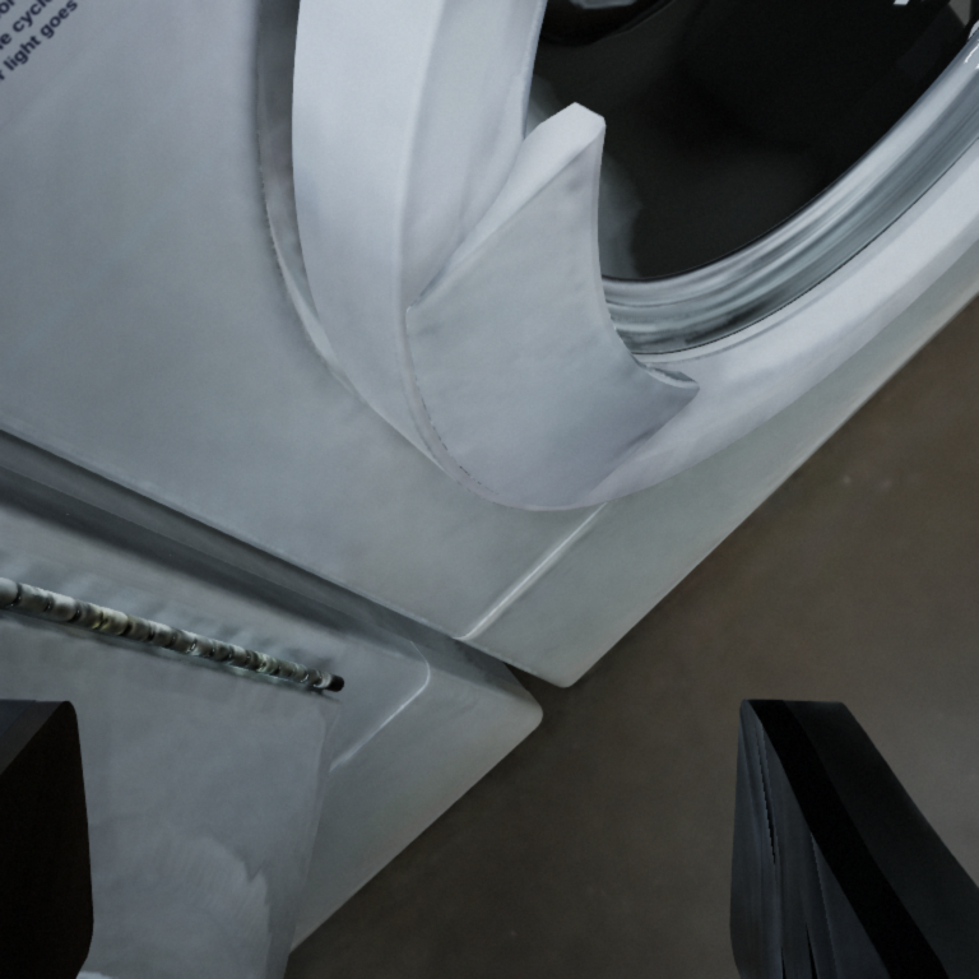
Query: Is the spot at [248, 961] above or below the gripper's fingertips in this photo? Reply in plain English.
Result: In the photo, the spot at [248, 961] is below the gripper's fingertips.
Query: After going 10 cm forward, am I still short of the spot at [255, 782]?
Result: Yep
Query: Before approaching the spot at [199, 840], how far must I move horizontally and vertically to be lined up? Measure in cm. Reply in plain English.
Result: 9.8 cm to the left and 16.6 cm down in the gripper's frame.
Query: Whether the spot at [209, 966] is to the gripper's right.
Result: Nope
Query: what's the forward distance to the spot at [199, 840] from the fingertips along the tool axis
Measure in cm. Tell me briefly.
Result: 28.0 cm more.
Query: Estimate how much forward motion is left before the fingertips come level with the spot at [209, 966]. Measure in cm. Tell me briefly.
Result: Close to 30.6 cm.
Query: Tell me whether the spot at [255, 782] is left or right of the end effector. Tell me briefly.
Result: Confirmed: left.
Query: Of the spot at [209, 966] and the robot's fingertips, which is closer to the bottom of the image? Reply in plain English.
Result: The spot at [209, 966] is closer to the bottom edge than the robot's fingertips.
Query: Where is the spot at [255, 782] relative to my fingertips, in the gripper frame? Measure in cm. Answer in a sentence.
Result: Measured from the fingertips in the end effector's frame, the spot at [255, 782] lies 8.4 cm to the left, 16.0 cm down and 31.2 cm forward.
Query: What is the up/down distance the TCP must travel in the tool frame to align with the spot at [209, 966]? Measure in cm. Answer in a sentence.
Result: It's 23.6 cm down.
